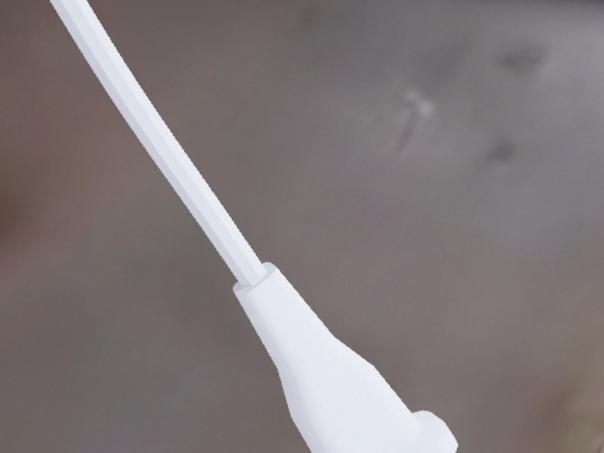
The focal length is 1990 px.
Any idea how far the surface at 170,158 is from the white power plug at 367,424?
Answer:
53 millimetres
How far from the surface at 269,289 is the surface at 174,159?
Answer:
25 millimetres
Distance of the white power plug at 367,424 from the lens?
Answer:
304 millimetres
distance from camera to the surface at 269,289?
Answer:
295 millimetres
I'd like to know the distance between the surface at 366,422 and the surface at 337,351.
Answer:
13 millimetres
